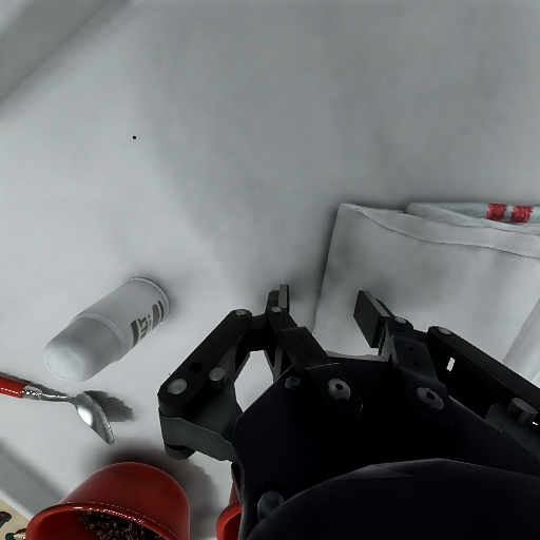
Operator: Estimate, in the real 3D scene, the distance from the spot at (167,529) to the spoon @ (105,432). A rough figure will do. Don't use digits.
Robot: Four inches.
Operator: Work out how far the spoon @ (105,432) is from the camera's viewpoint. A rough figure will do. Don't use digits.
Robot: Nine inches.
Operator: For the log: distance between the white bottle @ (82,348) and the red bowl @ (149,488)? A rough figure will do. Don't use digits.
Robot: Eight inches.
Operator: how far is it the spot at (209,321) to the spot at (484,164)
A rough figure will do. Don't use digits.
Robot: Eight inches.
